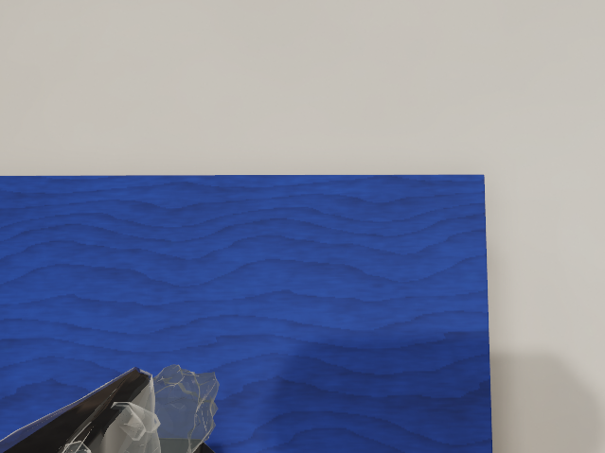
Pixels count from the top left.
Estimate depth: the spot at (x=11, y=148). 29.2 centimetres
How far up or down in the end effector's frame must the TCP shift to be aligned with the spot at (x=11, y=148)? down: 2.9 centimetres
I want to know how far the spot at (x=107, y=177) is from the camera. 24.2 centimetres
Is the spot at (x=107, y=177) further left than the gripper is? yes
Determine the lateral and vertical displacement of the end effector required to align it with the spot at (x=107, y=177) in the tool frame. left: 8.6 centimetres and down: 2.5 centimetres
